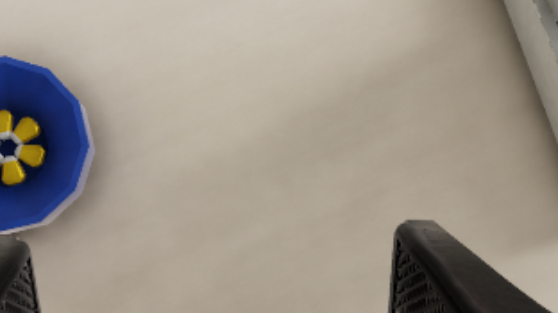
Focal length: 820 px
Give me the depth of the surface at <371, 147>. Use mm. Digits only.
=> 300
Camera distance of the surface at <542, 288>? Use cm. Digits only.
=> 30
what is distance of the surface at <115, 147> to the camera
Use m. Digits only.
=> 0.29
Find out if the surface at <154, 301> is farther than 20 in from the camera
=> No
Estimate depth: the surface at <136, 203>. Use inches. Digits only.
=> 11
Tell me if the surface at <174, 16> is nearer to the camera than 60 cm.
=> Yes
